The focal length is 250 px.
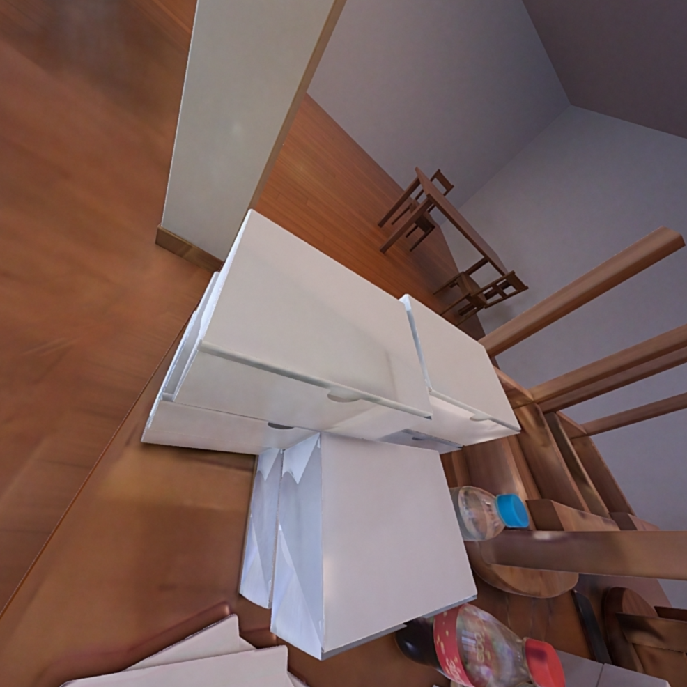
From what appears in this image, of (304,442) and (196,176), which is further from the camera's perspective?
(196,176)

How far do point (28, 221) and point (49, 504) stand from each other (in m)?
1.009

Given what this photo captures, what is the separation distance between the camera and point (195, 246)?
3.958 ft

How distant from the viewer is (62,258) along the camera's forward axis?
0.932 m

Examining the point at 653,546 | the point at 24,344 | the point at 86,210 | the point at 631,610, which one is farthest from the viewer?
the point at 86,210

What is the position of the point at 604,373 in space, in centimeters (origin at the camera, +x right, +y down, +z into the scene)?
(64.6, 7.7, 61.4)

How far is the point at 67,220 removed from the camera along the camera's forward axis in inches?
39.81

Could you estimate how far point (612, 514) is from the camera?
60.7 cm

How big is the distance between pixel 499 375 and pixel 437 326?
0.451 metres

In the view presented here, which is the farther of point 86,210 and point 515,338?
point 86,210

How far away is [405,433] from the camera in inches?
10.49

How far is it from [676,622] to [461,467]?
1.786ft

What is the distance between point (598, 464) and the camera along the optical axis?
86.2 cm

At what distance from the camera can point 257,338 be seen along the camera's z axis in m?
0.122

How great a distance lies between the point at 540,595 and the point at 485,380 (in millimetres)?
434

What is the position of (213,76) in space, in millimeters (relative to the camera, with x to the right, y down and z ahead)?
(-398, -814, 775)

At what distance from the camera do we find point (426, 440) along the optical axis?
28.8 centimetres
